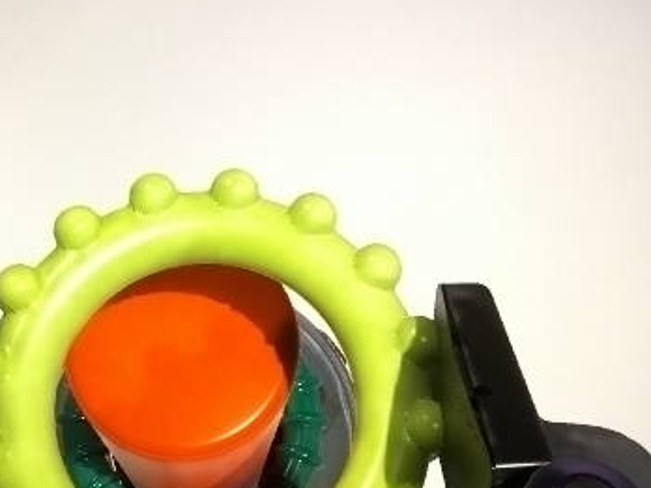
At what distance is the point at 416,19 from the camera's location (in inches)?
16.79

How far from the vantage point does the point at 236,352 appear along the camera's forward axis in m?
0.173

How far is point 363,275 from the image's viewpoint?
0.146 metres

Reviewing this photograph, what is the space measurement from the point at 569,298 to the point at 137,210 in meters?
0.271

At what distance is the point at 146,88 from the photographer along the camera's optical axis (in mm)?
404

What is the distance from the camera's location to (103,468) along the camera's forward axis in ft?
0.772

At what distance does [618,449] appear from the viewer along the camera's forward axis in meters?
0.118

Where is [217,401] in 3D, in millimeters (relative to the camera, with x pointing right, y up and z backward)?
(-18, -26, -170)

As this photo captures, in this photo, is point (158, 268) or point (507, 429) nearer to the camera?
point (507, 429)

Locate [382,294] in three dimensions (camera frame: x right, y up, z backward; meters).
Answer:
(0.008, -0.007, -0.146)

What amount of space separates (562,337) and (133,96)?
18.6 cm

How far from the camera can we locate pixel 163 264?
0.148 meters

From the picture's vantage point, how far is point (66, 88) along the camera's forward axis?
1.315ft

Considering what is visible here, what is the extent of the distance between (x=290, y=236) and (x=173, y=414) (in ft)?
0.135

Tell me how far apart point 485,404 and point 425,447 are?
23 mm

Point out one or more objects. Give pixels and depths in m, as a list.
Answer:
- green ring (182,221): 0.147 m

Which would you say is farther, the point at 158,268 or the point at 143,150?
the point at 143,150

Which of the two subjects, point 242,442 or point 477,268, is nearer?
point 242,442
